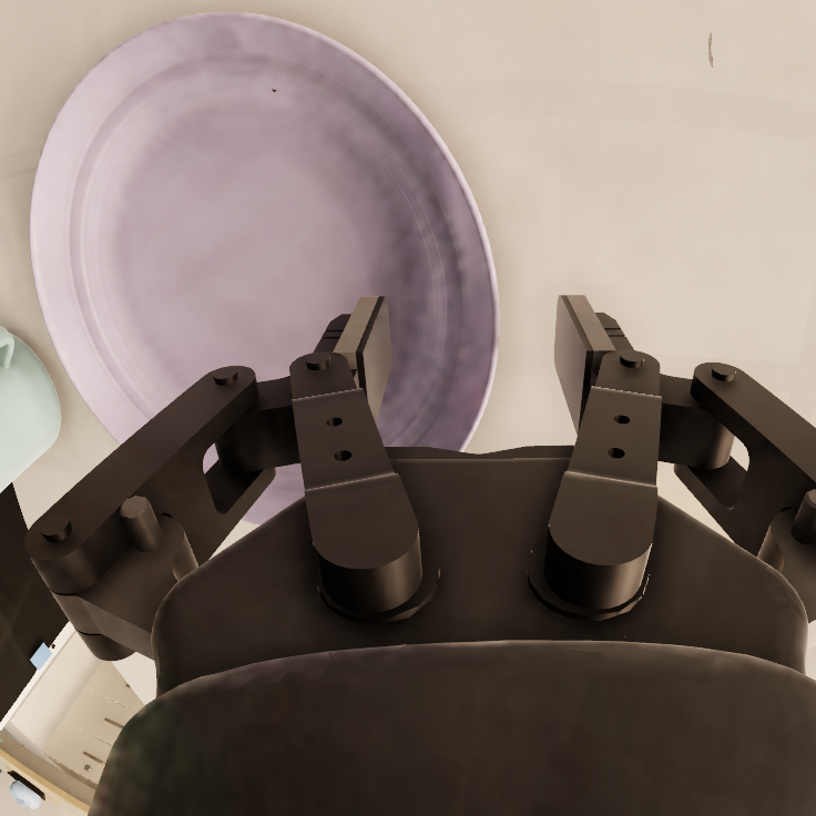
- the spot at pixel column 671, row 40 left/right of gripper: Right.
- the spot at pixel column 616, row 175 L/R of the gripper: Right.
- the spot at pixel column 671, row 40 vertical displacement from fingertip boresight, wrist camera: 8.2 cm up.
- the spot at pixel column 671, row 40 offset from the jaw tips along pointing direction: 3.0 cm.
